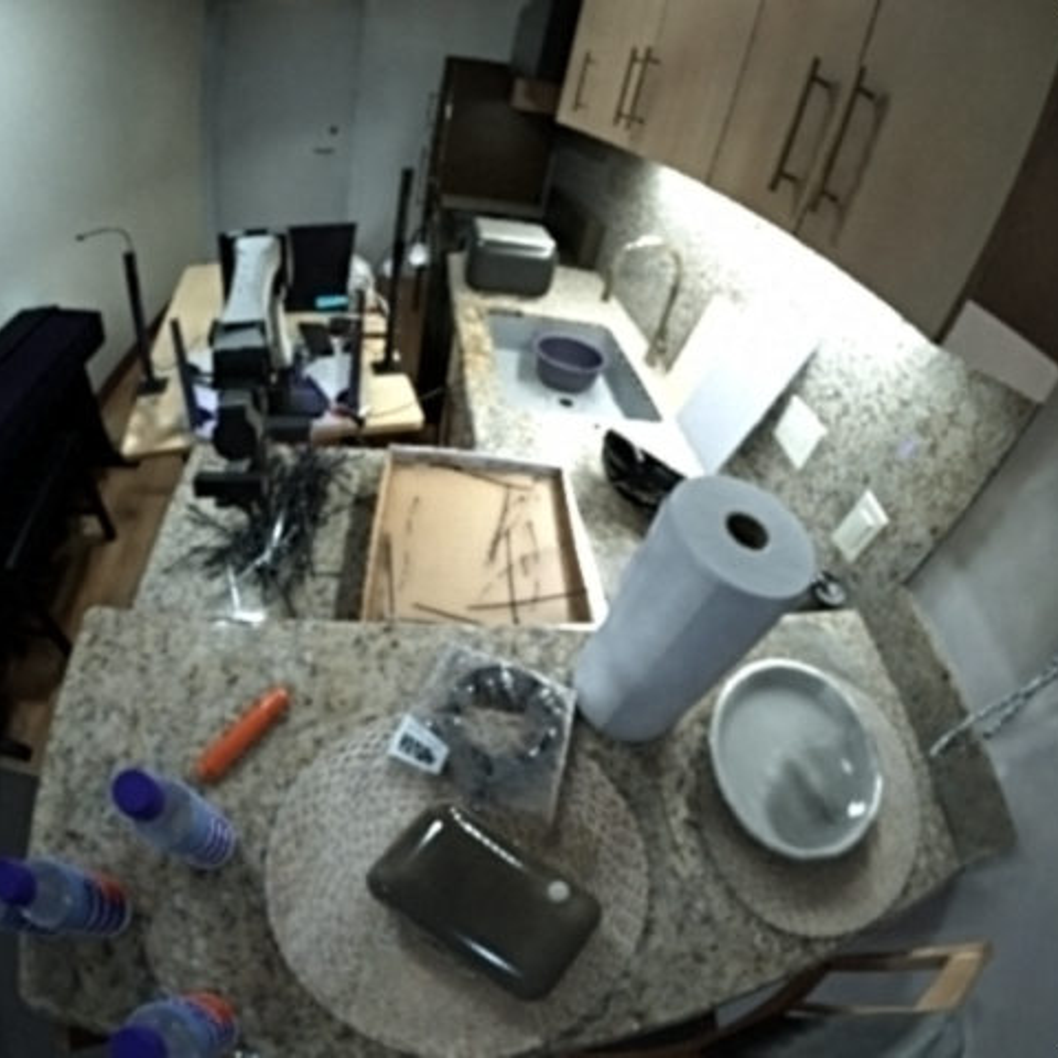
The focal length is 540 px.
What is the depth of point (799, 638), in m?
0.712
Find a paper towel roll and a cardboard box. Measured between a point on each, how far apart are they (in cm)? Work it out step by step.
Paper towel roll: pixel (677, 618), depth ~ 41.5 cm
Cardboard box: pixel (472, 508), depth ~ 94.7 cm
Gap in the image plane ~ 21.3 cm
Depth gap = 94.7 - 41.5 = 53.2 cm
Distance = sqrt(gap in the image plane**2 + depth gap**2) = sqrt(21.3**2 + 53.2**2) = 57.3 cm
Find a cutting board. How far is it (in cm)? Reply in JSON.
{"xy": [779, 351], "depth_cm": 95.1}
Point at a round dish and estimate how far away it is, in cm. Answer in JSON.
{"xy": [805, 770], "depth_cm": 55.2}
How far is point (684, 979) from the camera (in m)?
0.381
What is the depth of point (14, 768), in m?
1.082
